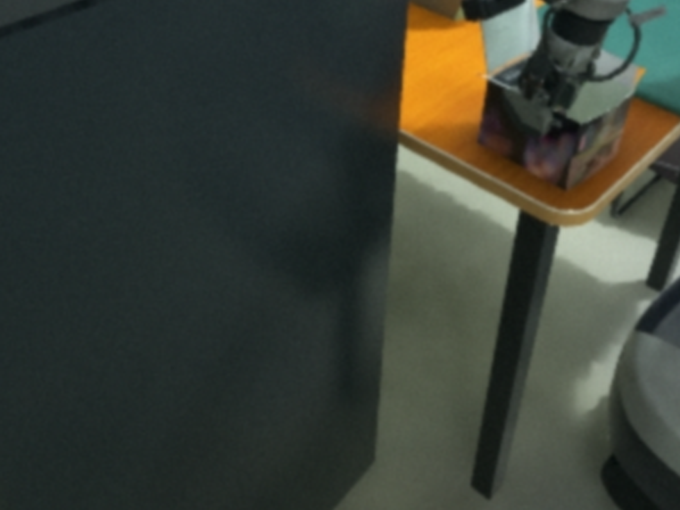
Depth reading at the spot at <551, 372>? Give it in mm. 1748 millimeters
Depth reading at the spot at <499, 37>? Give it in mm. 961 millimeters
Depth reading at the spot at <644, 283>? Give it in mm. 1936 millimeters
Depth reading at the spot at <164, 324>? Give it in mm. 844 millimeters
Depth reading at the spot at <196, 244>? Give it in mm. 816 millimeters
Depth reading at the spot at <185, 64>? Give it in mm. 682 millimeters
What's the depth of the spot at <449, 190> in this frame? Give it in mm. 2186 millimeters
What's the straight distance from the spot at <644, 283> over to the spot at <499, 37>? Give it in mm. 1154 millimeters
